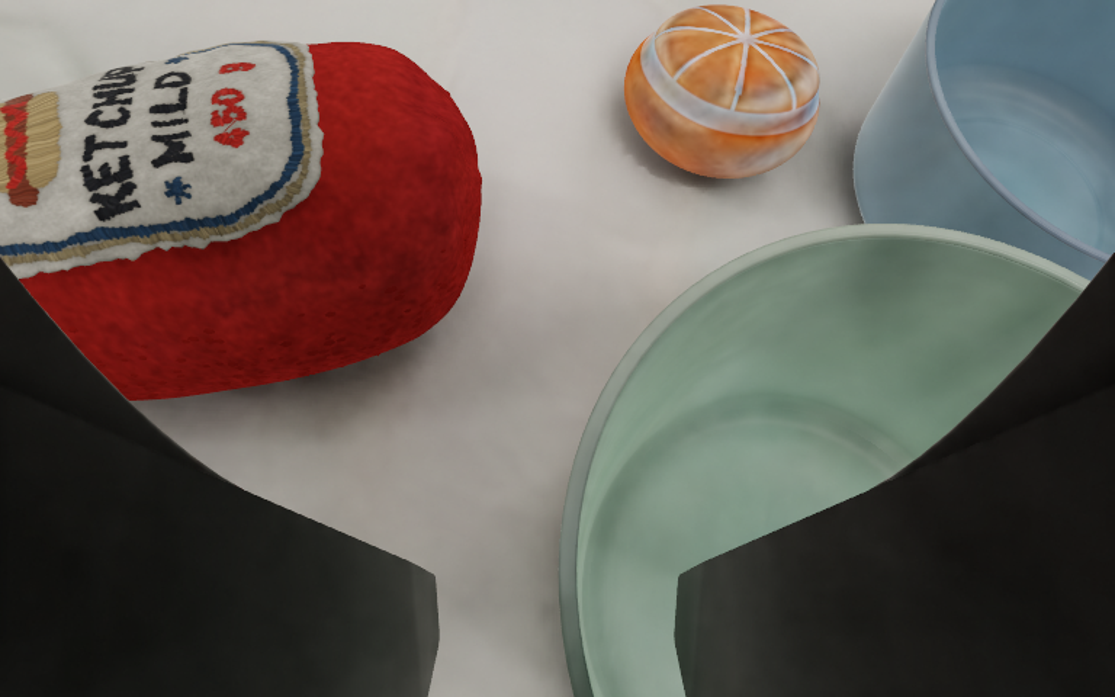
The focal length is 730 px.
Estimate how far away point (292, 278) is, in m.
0.150
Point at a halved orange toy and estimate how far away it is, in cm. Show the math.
Pixel: (738, 125)
Opposite edges: (624, 91), (818, 91)
Size in pixels = 818 - 624 = 194 px
Physical size ≈ 5.6 cm
Depth = focal length * physical size / size in pixels = 730 * 5.6 / 194 = 21.1 cm
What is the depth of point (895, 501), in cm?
4.1
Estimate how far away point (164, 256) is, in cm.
14.3
